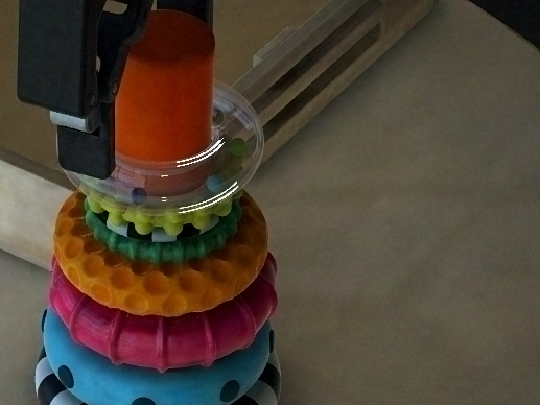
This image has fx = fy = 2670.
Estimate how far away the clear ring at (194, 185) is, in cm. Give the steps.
True size ≈ 7.4 cm
Edge pixels: (107, 206), (257, 116)
Size in the image = √((257 - 107)² + (206 - 116)²) = 175 px
Distance from the camera = focal length × true size / size in the image = 2670 × 7.4 / 175 = 112.9 cm
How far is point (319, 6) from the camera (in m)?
1.399
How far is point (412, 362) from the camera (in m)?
1.186
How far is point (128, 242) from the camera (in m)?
1.076
